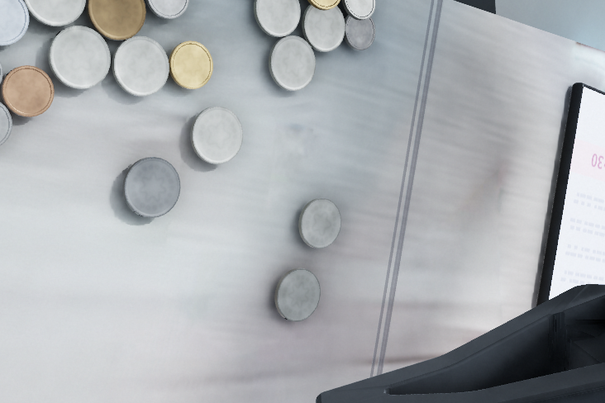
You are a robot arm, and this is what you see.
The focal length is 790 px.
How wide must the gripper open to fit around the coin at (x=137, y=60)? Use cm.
2.4 cm.

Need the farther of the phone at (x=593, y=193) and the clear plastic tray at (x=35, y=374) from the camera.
The phone.

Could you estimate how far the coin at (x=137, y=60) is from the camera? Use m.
0.315 m.

